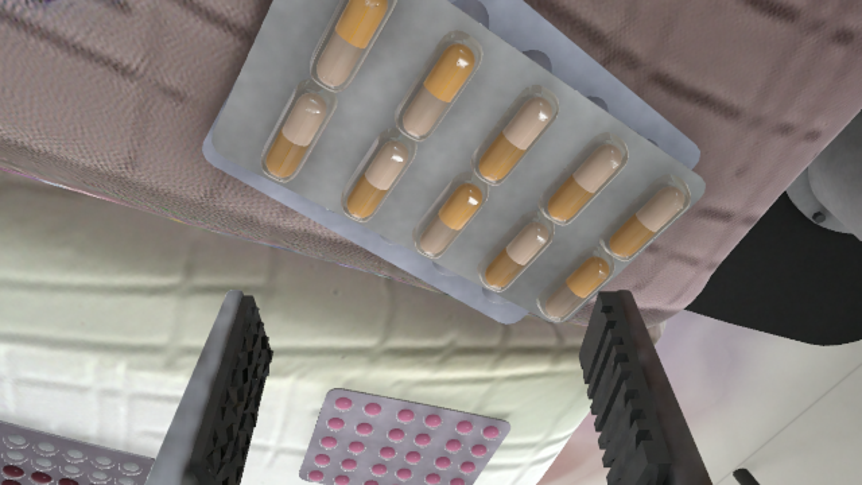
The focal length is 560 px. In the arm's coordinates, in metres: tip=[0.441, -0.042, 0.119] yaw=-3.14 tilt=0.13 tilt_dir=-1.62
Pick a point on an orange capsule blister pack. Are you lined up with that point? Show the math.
Orange capsule blister pack: at (480, 158)
Going straight down, the gripper lands at: (428, 253)
Offset right in the picture ~ 0.011 m
Offset up in the picture ~ 0.034 m
Picture right, in the arm's axes = (cos(yaw), sin(yaw)) = (cos(-3.14), sin(-3.14)) = (-1.000, -0.002)
Picture up, in the arm's axes = (-sin(yaw), cos(yaw)) = (0.002, -1.000)
Move = offset right * picture right + offset up * picture up = 0.011 * (-1.000, -0.002) + 0.034 * (0.002, -1.000) = (-0.011, -0.034) m
Goal = tip + move = (0.441, -0.042) + (-0.011, -0.034) = (0.430, -0.076) m
Length of the move = sqrt((-0.011)**2 + (-0.034)**2) = 0.036 m
Lined up (within 0.02 m)? 0.036 >= 0.02, so no
